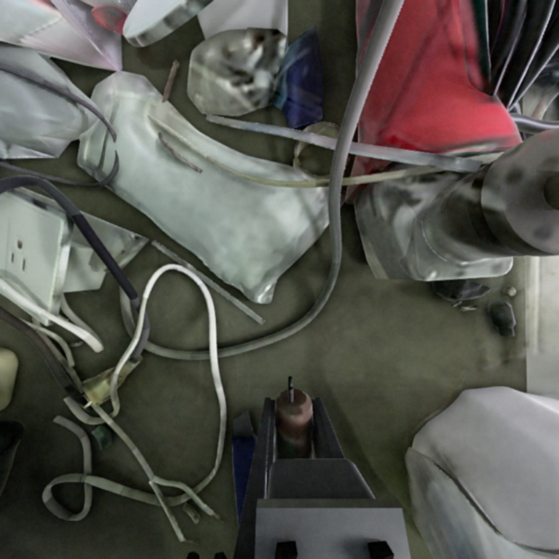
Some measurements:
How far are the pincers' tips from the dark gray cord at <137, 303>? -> 0.148 m
